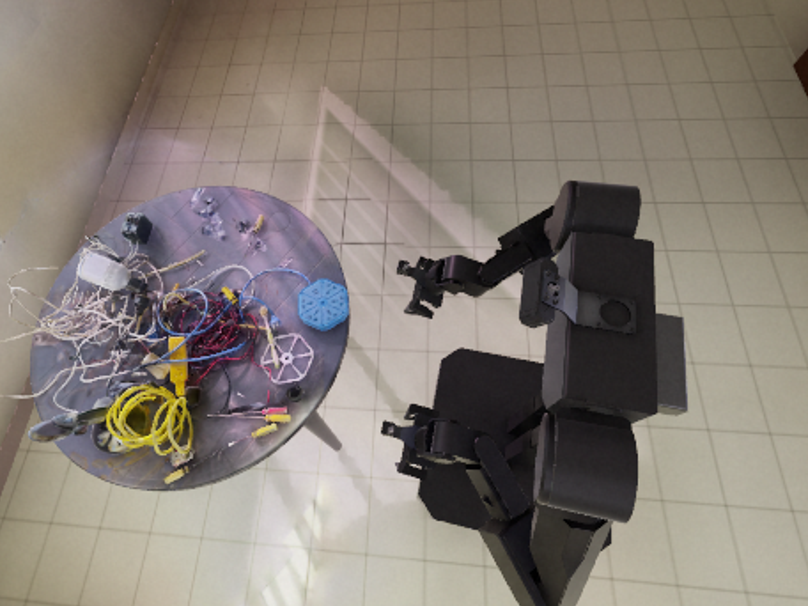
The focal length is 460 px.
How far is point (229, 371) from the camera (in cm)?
125.9
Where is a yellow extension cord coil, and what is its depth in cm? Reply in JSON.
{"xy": [119, 392], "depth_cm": 119.9}
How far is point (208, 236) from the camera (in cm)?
145.9
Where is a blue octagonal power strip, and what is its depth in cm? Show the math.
Pixel: (330, 300)
Edge pixels: (297, 304), (349, 304)
Apparent size = 349 - 297 = 52 px
Actual size ≈ 14.7 cm
Distance from the camera = focal length * actual size / apparent size = 460 * 14.7 / 52 = 130.0 cm
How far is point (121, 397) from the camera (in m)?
1.15
